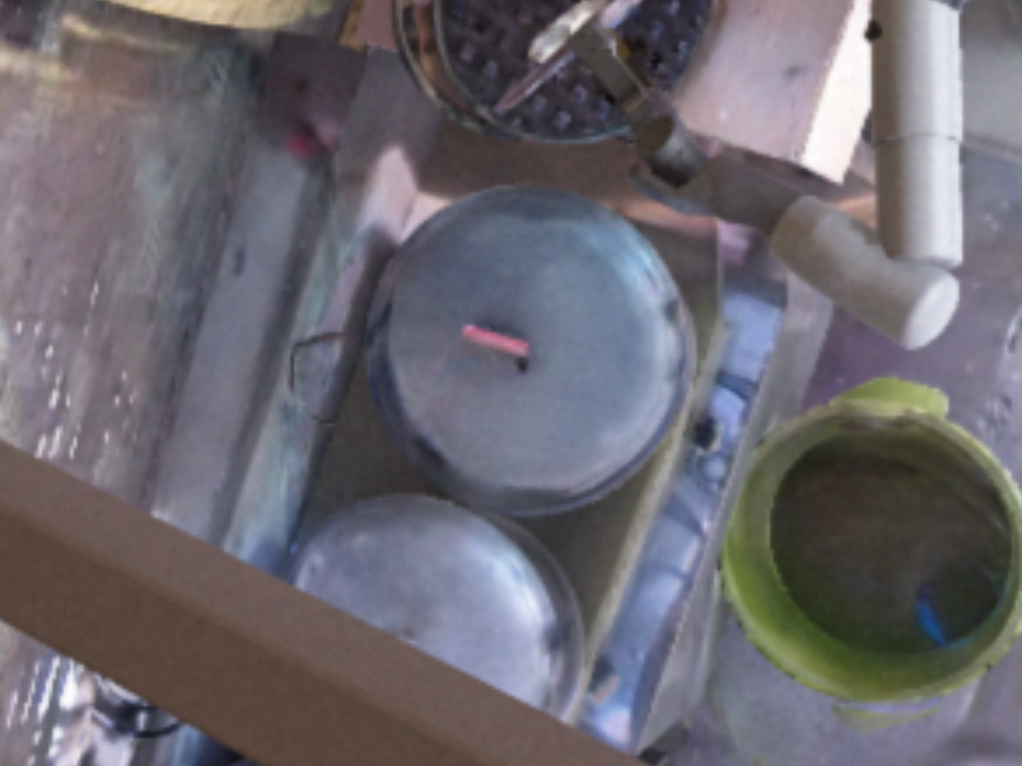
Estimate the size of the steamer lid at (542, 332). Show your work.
True size ≈ 48.3 cm
Edges: (411, 464), (641, 234)
Size in the image = √((641 − 411)² + (464 − 234)²) = 325 px
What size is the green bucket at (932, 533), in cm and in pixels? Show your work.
True size ≈ 49.4 cm
Edges: (771, 430), (979, 674)
Size in the image = √((979 − 771)² + (674 − 430)²) = 321 px
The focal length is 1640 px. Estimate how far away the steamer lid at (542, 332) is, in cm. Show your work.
Distance = focal length × true size / size in the image = 1640 × 48.3 / 325 = 243.7 cm
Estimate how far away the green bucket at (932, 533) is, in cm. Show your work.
Distance = focal length × true size / size in the image = 1640 × 49.4 / 321 = 252.4 cm
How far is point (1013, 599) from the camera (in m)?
2.56
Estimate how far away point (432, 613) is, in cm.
236.3
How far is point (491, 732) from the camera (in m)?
0.66
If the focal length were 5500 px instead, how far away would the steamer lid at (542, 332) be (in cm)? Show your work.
Distance = focal length × true size / size in the image = 5500 × 48.3 / 325 = 817.4 cm
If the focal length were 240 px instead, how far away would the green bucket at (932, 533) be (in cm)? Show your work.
Distance = focal length × true size / size in the image = 240 × 49.4 / 321 = 36.9 cm
